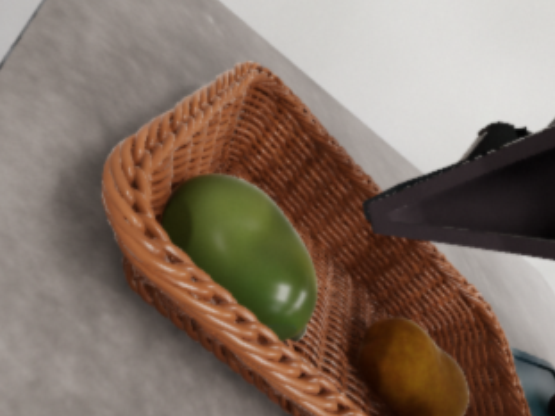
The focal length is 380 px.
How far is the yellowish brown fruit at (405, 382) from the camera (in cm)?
22.5
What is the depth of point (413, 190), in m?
0.119
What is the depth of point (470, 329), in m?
0.313
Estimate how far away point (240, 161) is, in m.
0.277
